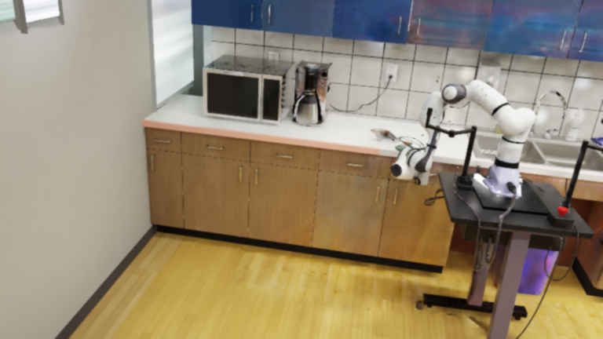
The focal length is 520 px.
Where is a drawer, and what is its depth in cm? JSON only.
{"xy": [230, 152], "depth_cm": 320.9}
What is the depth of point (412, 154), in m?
2.71
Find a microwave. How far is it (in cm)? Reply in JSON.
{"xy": [249, 95], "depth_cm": 319.1}
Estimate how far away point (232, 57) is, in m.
3.48
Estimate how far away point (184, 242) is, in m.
3.53
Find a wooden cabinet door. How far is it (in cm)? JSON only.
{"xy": [350, 224], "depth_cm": 327.1}
